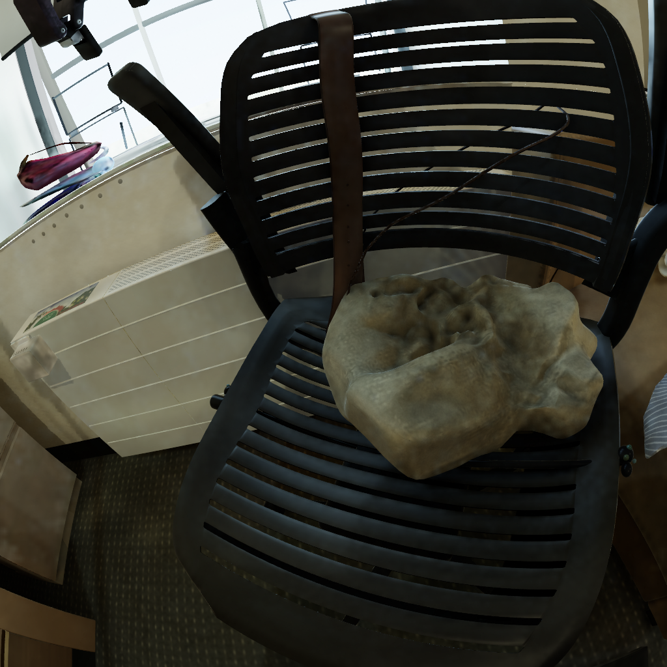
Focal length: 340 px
Where along the depth axis is the black chair at pixel <535, 605>, counting from the camera? Round it. Tell me briefly. Answer: I'd estimate 7 inches.
Would you say the curved dark brown band at pixel <346, 132> is behind the surface at <595, 550>, depth-wise, from the camera's view? Answer: yes
Report the point-to-point distance between the surface at <423, 2> and the black chair at pixel <535, 605>. Round it. Tell me briefly. Answer: Just about 24 inches.
i need the depth for the surface at <286, 56>
Round it. Tell me briefly. Answer: Approximately 12 inches.
Does the camera see the surface at <221, 120> at a greater distance than the surface at <635, 272>? Answer: yes
